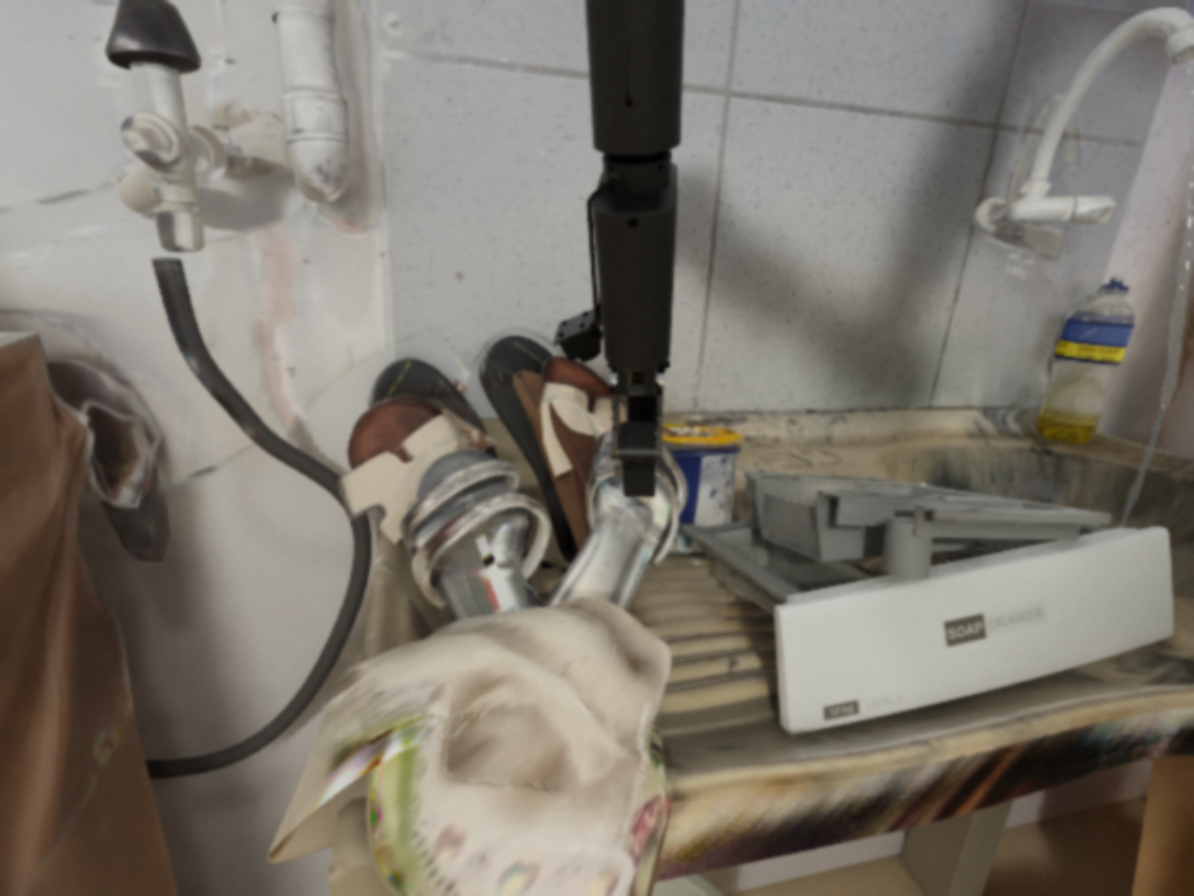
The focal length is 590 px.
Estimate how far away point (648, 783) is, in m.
0.237
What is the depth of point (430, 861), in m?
0.209
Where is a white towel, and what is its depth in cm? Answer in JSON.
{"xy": [545, 809], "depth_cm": 21.9}
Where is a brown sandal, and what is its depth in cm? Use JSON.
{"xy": [392, 452], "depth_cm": 50.1}
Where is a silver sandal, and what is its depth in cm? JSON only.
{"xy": [461, 544], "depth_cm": 44.4}
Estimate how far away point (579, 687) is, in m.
0.240
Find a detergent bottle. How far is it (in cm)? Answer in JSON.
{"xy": [1101, 318], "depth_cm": 78.5}
